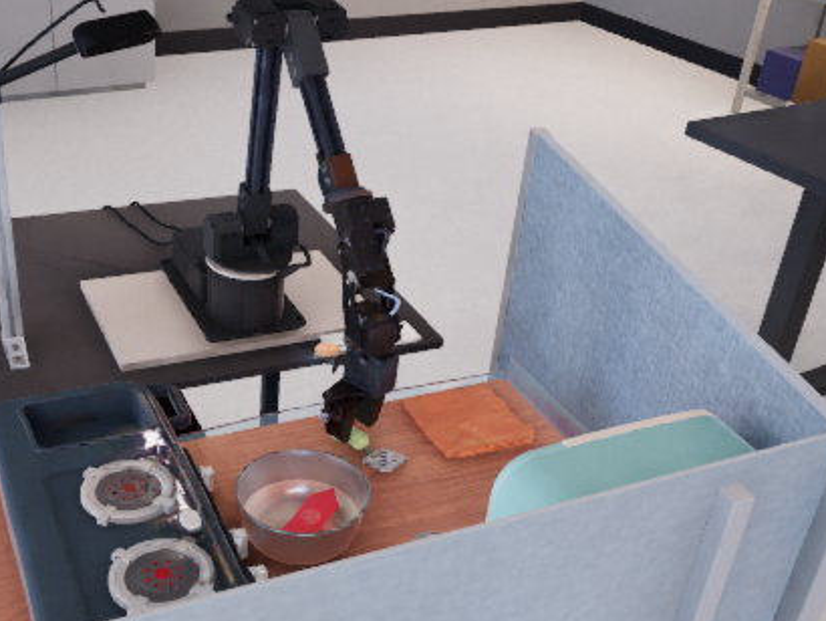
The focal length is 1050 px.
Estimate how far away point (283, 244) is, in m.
1.18
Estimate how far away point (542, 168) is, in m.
1.30
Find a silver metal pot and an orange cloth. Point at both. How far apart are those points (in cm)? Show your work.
Silver metal pot: at (279, 490), depth ≈ 96.5 cm
Orange cloth: at (446, 426), depth ≈ 107.9 cm
Difference in the image plane ≈ 17.1 cm
Depth difference = 107.9 - 96.5 = 11.4 cm
Straight-line distance = √(difference in the image plane² + depth difference²) = √(17.1² + 11.4²) = 20.6 cm
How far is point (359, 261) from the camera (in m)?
0.94
